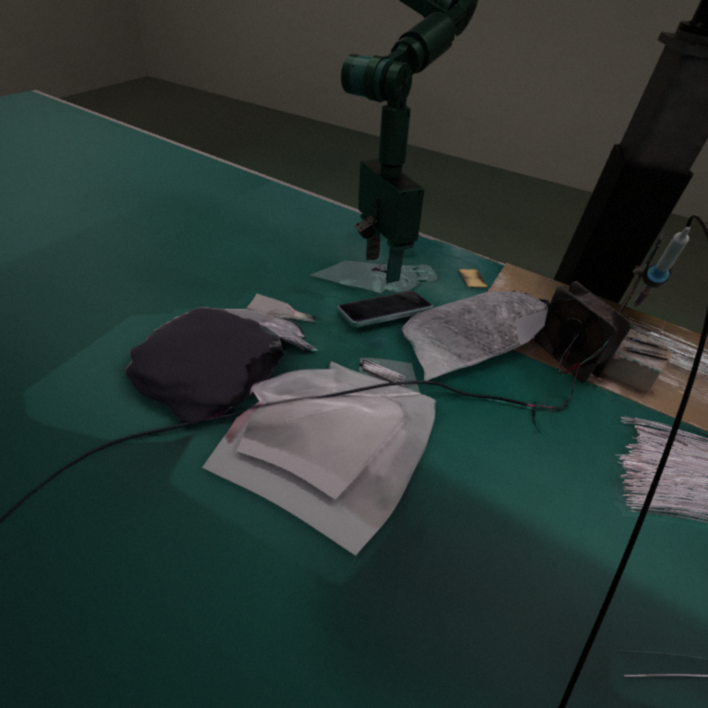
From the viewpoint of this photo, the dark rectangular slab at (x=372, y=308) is 87.1 cm away.
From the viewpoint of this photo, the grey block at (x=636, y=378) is 78.7 cm away.
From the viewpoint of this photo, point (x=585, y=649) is 37.6 cm away.
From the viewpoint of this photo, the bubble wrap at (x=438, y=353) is 78.4 cm away.
